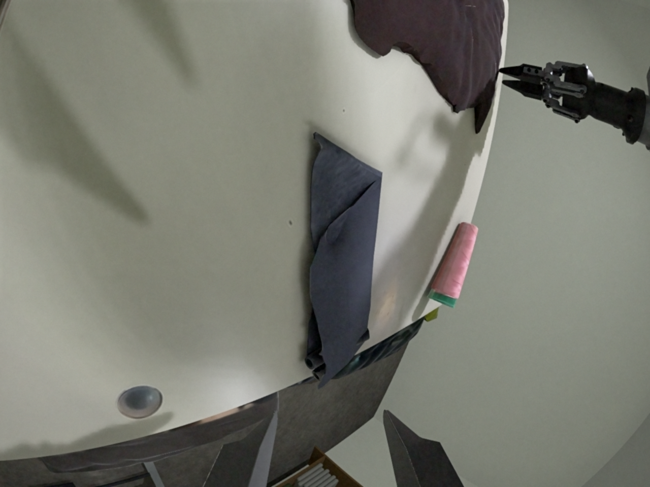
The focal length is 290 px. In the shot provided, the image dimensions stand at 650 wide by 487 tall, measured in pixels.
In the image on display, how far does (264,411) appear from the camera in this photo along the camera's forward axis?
1.07 meters

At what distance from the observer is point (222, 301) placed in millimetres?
134

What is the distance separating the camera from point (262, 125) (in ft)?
0.38

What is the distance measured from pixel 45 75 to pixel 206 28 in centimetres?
6.1

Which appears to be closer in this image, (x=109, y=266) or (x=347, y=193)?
(x=109, y=266)

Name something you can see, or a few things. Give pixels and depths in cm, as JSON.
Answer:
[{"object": "pink thread cone", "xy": [446, 280], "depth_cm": 32.3}, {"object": "grey blue fabric scrap", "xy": [345, 225], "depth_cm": 17.6}]

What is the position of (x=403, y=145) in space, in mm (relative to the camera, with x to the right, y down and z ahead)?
(56, -70, 195)

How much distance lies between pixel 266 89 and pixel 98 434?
195mm

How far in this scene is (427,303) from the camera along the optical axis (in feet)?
1.19

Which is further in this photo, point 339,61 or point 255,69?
point 339,61

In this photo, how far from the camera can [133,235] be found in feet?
0.30

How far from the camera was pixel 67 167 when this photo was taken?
6.7cm

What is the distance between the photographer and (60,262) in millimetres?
73

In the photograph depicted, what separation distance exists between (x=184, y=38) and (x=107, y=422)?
18.2 centimetres

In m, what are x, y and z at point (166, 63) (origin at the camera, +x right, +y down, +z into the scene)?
(-0.056, -0.064, 0.077)

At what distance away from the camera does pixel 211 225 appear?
0.12 meters

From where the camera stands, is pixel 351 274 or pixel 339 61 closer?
pixel 339 61

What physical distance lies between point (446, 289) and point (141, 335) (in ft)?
1.02
